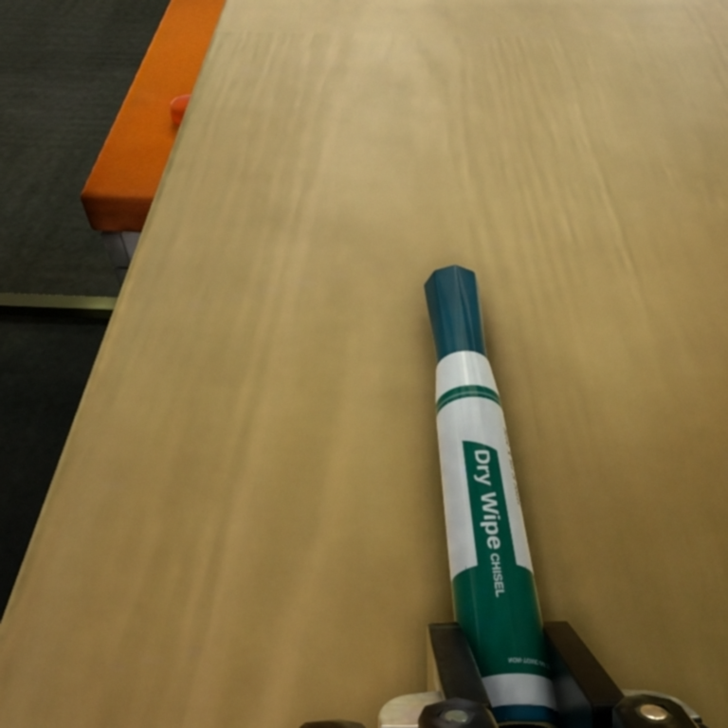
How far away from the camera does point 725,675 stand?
6.55 inches

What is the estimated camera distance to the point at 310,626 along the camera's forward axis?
0.17 meters

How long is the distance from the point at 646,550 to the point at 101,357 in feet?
0.54

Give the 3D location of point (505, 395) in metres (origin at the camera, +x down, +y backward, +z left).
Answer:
(0.009, -0.216, -0.042)

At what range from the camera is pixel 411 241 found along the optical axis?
0.846 feet

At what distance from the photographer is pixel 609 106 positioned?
312 millimetres

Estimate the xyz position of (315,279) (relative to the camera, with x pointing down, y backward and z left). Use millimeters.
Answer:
(-29, -246, 16)

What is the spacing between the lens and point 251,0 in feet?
1.22

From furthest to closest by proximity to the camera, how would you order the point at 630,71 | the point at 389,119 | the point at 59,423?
the point at 59,423, the point at 630,71, the point at 389,119

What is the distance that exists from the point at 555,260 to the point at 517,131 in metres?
0.08

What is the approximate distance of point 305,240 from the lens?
25.8 centimetres

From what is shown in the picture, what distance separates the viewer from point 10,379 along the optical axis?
1.20 metres

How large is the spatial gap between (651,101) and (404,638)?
254 mm

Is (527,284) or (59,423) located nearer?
(527,284)

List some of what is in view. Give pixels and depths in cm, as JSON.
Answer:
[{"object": "marker", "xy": [511, 612], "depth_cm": 15.1}]

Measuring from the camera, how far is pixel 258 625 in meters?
0.17

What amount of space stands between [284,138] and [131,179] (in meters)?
0.39

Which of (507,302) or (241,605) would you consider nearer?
(241,605)
